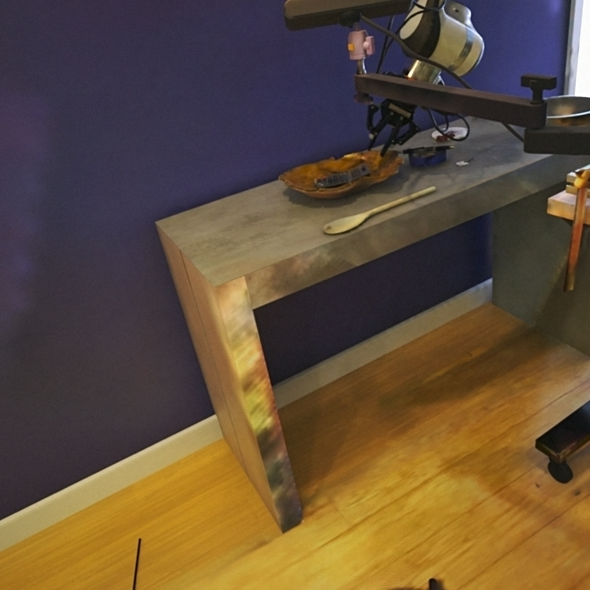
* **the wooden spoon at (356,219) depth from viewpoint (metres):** 1.2
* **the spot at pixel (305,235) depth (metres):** 1.2
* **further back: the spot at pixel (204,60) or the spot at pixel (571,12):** spot at pixel (571,12)
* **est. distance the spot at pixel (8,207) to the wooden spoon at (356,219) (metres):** 0.8
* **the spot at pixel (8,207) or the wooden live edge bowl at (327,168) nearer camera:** spot at pixel (8,207)
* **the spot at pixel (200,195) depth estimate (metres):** 1.5
